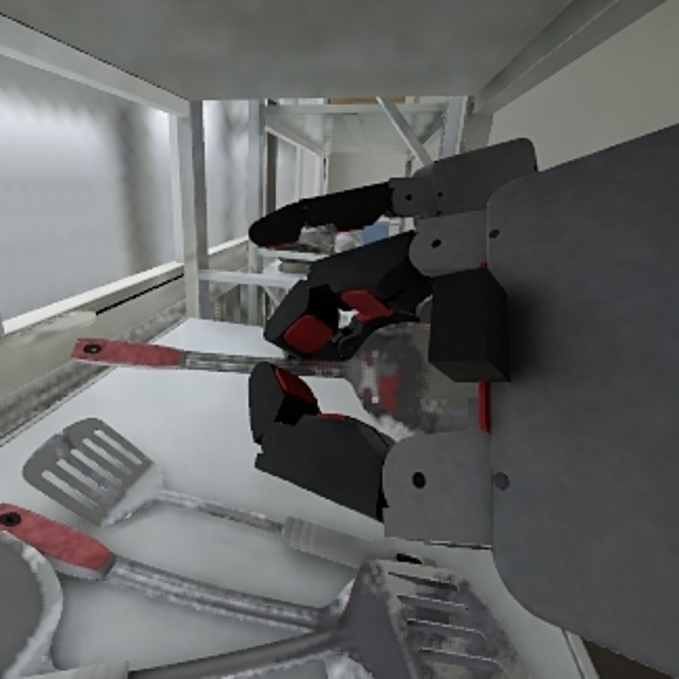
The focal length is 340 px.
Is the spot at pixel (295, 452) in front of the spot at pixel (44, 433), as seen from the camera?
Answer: yes
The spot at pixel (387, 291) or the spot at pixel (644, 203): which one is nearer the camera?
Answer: the spot at pixel (644, 203)
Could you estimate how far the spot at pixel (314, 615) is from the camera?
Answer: about 9.3 inches
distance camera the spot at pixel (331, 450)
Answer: about 7.5 inches
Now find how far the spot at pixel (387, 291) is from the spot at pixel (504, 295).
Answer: about 3.1 inches
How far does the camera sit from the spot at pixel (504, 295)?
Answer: about 6.3 inches
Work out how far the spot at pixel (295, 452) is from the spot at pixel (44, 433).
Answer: about 12.7 inches
